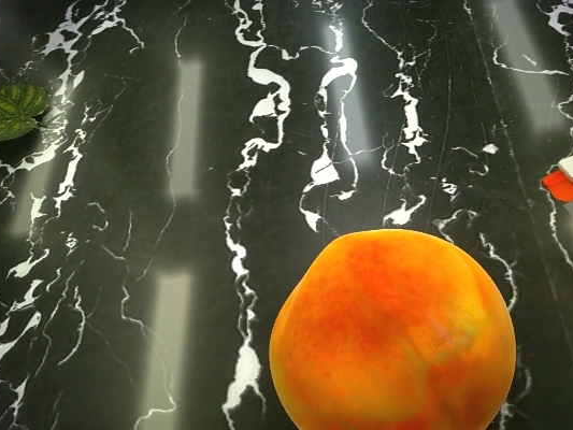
| the green leaf at <2, 122> or the spot at <425, 228> nearer camera | The spot at <425, 228>. |
| depth reading for the spot at <87, 402> | 267 mm. |
| est. distance the green leaf at <2, 122> to the spot at <558, 380> | 336 mm. |
